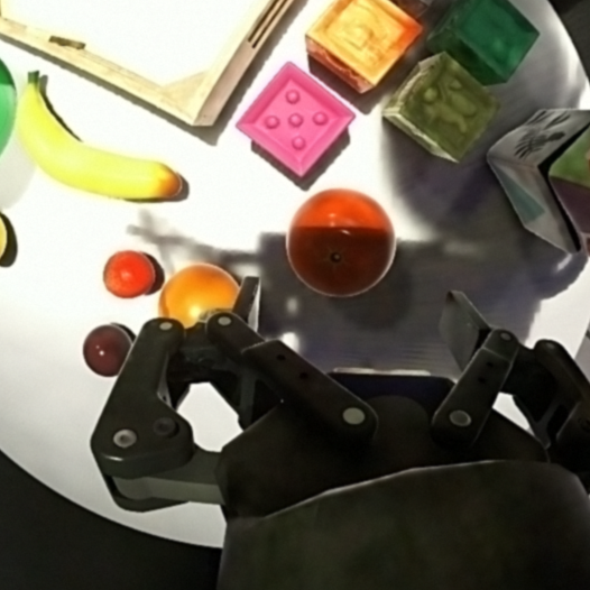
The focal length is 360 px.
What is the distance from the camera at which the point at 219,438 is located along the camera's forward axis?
0.40 metres

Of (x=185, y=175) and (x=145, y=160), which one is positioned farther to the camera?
(x=185, y=175)

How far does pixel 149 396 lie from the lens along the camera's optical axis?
80mm

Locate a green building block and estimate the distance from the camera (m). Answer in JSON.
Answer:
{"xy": [470, 36], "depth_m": 0.169}

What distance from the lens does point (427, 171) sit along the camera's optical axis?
26.0cm

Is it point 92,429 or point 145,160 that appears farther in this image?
point 92,429

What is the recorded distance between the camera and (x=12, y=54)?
0.681ft

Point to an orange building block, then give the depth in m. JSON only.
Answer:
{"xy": [356, 49], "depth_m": 0.179}

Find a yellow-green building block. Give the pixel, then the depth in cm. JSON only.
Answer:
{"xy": [438, 116], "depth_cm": 19.5}

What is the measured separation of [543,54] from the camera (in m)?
0.21

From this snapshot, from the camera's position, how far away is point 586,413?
0.08 metres

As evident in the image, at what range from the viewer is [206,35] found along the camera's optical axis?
0.694ft

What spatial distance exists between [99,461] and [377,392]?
0.07 m

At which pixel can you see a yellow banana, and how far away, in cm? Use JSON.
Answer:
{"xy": [131, 174], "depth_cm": 23.1}

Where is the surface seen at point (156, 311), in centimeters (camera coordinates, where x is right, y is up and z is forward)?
(-13.0, -1.6, 32.2)

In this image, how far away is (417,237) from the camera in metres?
0.28

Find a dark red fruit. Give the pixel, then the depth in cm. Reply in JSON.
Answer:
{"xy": [328, 258], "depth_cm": 22.1}

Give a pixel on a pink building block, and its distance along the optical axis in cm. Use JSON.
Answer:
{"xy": [288, 104], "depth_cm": 19.7}

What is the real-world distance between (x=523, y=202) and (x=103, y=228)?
35.1 cm

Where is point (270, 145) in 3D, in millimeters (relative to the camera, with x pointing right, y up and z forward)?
(-14, 91, 206)

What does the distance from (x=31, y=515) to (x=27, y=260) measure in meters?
0.68

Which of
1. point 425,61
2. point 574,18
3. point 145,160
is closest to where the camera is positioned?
point 425,61

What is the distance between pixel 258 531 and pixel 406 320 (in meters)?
0.29
